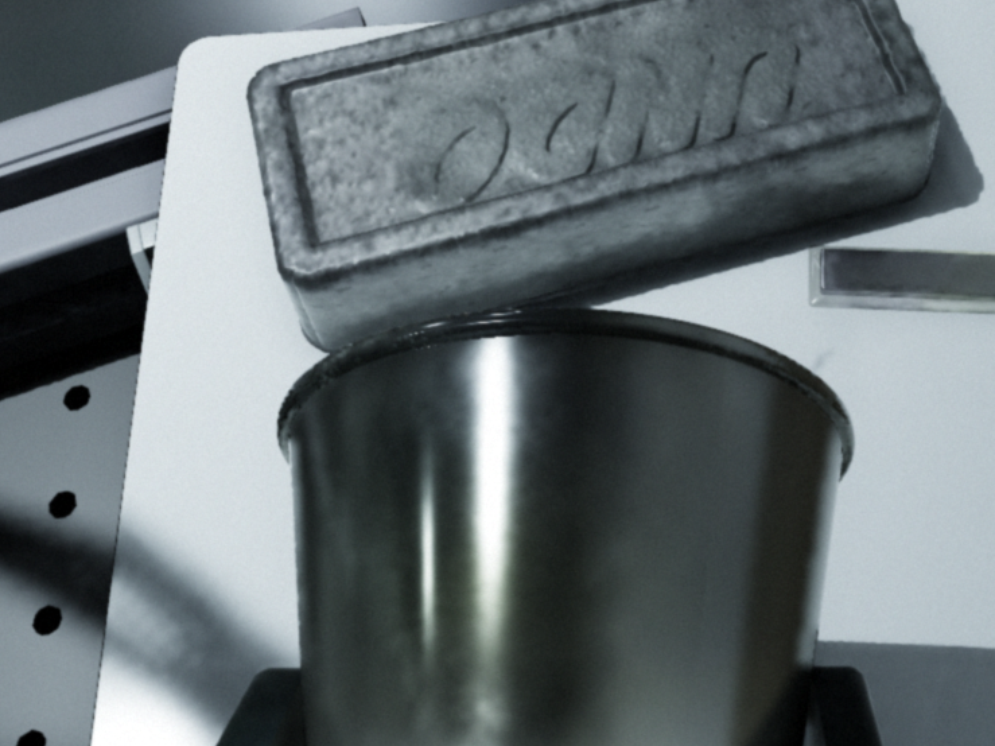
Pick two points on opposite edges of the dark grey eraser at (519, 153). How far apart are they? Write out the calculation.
Actual size ≈ 12.6 cm
Opposite edges: (267, 216), (920, 55)
Apparent size = √((920 - 267)² + (216 - 55)²) = 673 px
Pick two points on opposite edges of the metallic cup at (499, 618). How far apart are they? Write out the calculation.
Actual size ≈ 5.7 cm
Opposite edges: (297, 618), (819, 618)
Apparent size = 819 - 297 = 522 px
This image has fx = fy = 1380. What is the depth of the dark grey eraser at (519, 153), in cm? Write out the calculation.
Depth = focal length · actual size / apparent size = 1380 · 12.6 / 673 = 25.8 cm
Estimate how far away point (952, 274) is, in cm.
26.9
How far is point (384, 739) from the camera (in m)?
0.14
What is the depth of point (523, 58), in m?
0.27
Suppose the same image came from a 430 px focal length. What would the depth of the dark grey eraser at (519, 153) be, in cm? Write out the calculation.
Depth = focal length · actual size / apparent size = 430 · 12.6 / 673 = 8.1 cm
